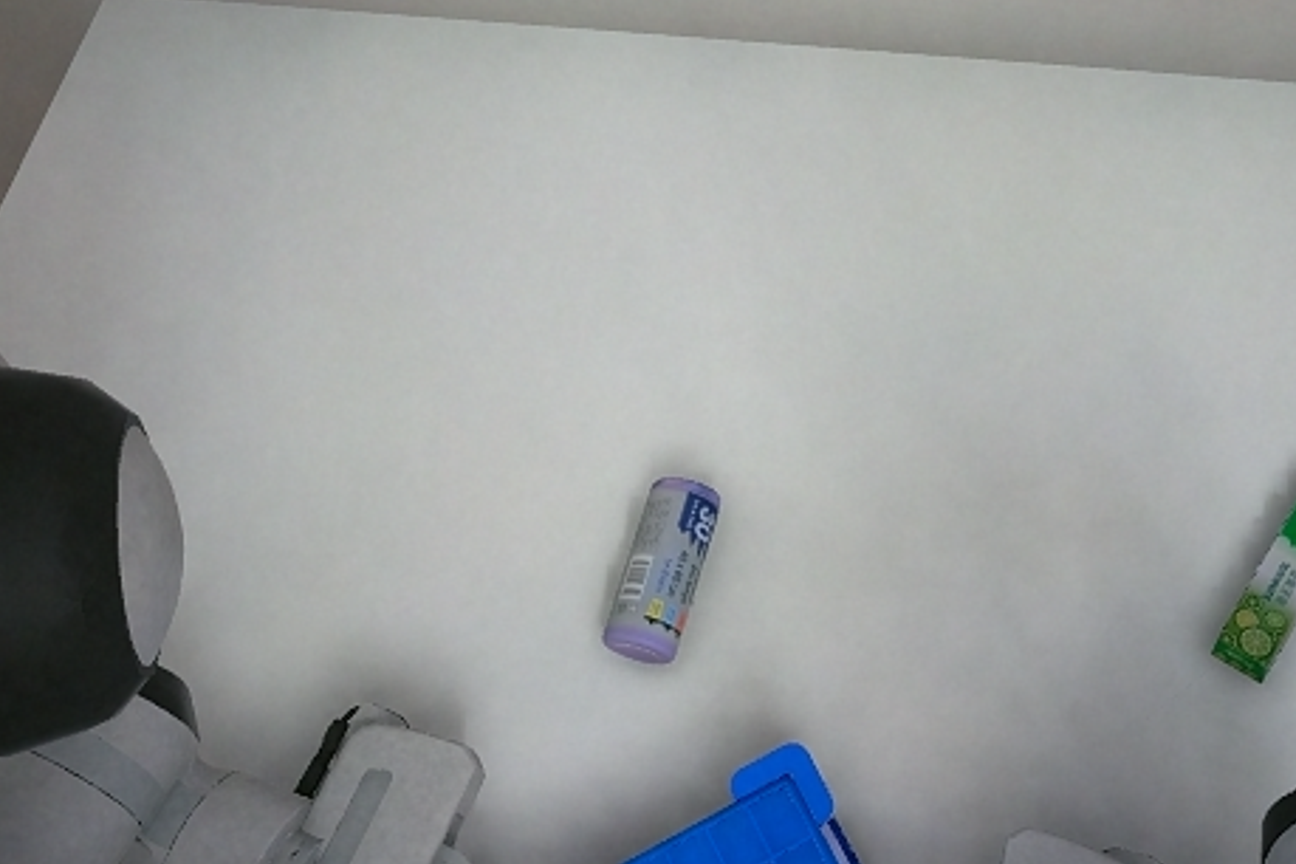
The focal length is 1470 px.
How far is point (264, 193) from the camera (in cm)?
112.8
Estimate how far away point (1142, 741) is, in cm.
88.5
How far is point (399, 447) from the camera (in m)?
1.013
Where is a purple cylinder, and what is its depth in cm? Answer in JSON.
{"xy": [662, 602], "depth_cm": 89.8}
